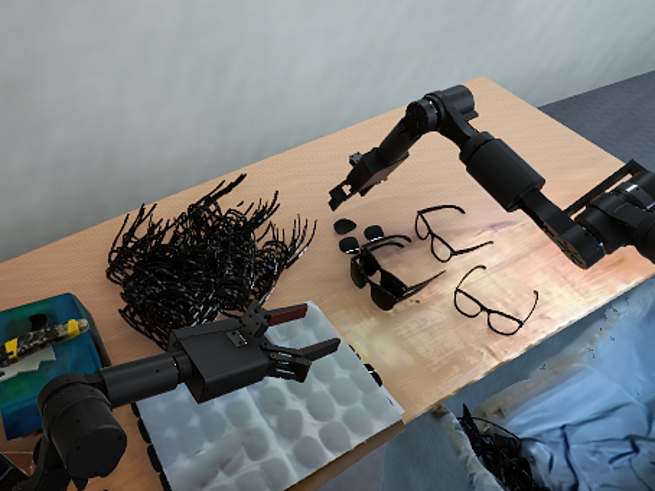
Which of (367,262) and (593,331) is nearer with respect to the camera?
(367,262)

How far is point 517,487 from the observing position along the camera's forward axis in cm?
122.5

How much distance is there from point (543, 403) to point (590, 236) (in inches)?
29.64

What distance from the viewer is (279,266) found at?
1.212 metres

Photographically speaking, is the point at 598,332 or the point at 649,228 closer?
the point at 649,228

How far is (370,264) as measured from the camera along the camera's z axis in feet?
3.886

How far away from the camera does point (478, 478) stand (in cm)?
97.8

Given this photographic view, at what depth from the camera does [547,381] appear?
1.429m

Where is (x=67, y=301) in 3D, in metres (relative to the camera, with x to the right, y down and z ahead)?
(-0.519, 0.111, 1.047)

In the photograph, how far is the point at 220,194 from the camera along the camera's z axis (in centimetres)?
134.8

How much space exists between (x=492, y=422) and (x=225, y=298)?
2.359 ft

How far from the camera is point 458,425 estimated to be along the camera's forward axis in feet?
3.367

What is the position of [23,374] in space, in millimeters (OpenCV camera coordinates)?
(-527, 225, 905)

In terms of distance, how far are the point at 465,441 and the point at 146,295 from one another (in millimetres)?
667

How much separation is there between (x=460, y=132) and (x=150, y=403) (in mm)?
706

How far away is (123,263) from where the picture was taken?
4.061ft

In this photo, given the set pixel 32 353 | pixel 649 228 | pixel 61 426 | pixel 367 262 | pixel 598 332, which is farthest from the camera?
pixel 598 332

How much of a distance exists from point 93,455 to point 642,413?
4.450 feet

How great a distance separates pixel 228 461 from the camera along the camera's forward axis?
0.887 m

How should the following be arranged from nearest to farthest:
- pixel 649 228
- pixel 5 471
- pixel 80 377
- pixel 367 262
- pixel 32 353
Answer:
1. pixel 80 377
2. pixel 649 228
3. pixel 5 471
4. pixel 32 353
5. pixel 367 262

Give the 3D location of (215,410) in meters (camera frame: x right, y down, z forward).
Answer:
(-0.197, 0.290, 0.944)

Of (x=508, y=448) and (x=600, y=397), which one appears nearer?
(x=508, y=448)

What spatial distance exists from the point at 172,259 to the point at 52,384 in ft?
2.069
